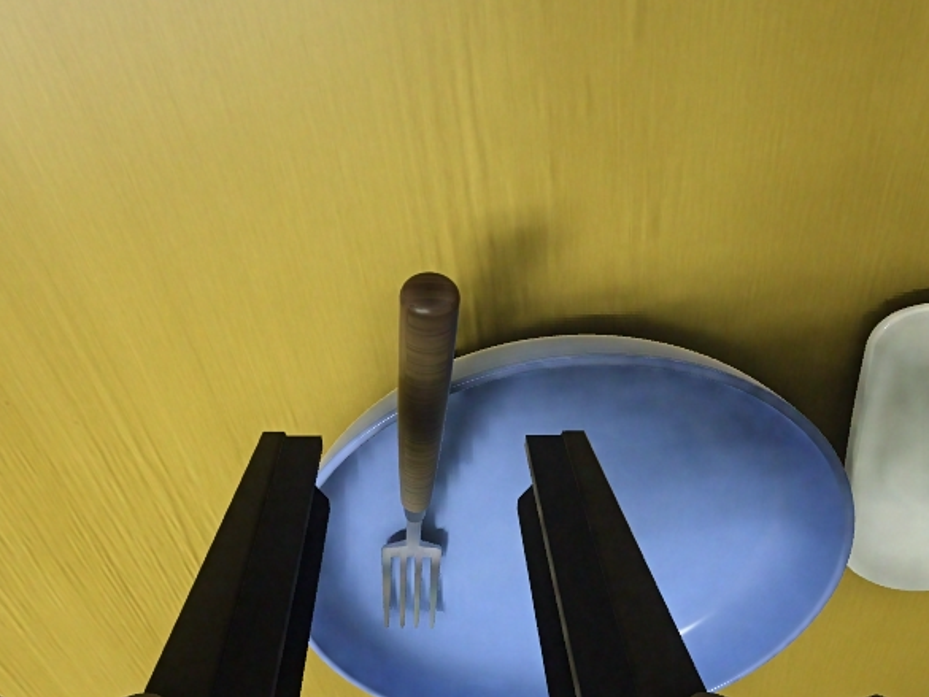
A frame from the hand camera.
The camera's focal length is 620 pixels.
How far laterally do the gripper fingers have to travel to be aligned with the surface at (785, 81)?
0.100 m to the right.
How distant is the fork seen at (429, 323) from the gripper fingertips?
0.032 m.
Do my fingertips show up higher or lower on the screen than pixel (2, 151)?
Lower.
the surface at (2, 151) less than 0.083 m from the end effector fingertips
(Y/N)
N.
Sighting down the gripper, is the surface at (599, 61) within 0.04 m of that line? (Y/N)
N.
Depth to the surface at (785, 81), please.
0.170 m.
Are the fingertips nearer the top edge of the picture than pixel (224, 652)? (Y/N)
Y.
